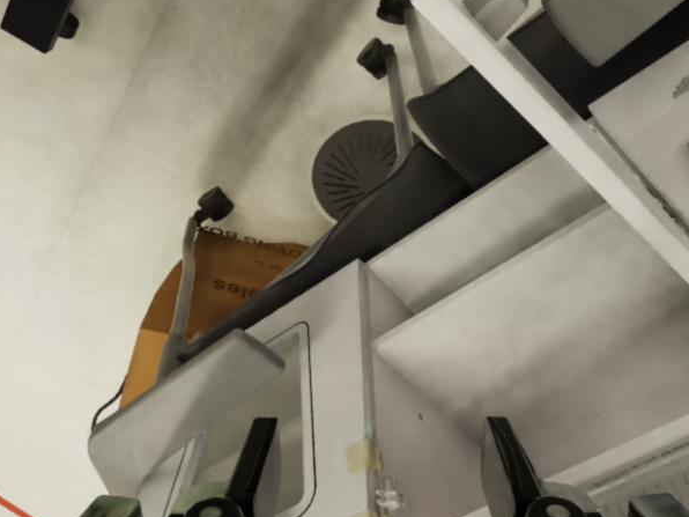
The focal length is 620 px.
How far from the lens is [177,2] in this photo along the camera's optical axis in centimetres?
94.5

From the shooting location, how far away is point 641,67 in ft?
1.758

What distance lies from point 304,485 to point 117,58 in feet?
2.678

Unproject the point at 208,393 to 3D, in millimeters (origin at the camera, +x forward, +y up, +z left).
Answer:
(494, -106, 107)

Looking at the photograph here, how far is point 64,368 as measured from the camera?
4.620ft

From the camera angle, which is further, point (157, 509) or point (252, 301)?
point (252, 301)

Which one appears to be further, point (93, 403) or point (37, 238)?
point (93, 403)

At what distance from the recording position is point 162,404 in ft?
1.649

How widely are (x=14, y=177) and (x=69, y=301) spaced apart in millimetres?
289

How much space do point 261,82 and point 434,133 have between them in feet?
1.635

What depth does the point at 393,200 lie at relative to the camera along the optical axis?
610 mm

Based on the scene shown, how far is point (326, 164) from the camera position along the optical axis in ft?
3.602

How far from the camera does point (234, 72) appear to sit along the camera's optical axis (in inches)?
39.63

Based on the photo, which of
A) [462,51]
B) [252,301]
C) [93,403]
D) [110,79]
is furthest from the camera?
[93,403]

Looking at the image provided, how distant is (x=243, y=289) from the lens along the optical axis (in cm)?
104.3

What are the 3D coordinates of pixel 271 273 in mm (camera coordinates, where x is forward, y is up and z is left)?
(1103, -26, 130)

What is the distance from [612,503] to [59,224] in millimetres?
1136
